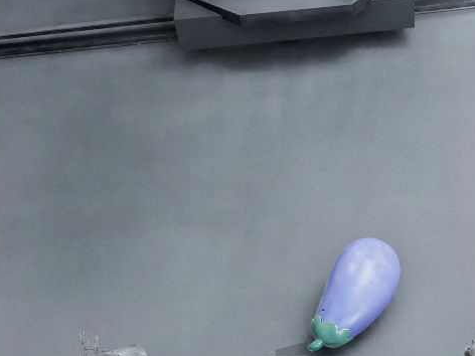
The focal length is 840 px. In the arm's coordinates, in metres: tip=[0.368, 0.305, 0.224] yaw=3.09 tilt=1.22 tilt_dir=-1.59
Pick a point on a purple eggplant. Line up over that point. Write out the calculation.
Purple eggplant: at (366, 277)
Spot straight below the gripper: below the image
Gap right in the image ~ 0.010 m
Gap up in the image ~ 0.215 m
Image right, in the arm's axes = (cos(yaw), sin(yaw)) = (cos(3.09), sin(3.09)) = (-0.999, 0.052)
Image up, in the arm's axes = (-sin(yaw), cos(yaw)) = (-0.052, -0.999)
Move = gap right * image right + gap up * image up = 0.010 * (-0.999, 0.052) + 0.215 * (-0.052, -0.999) = (-0.021, -0.214) m
Goal = tip + move = (0.368, 0.305) + (-0.021, -0.214) = (0.347, 0.091) m
Length of the move = sqrt((-0.021)**2 + (-0.214)**2) = 0.215 m
Lined up before moving (within 0.02 m)? 0.215 >= 0.02, so no
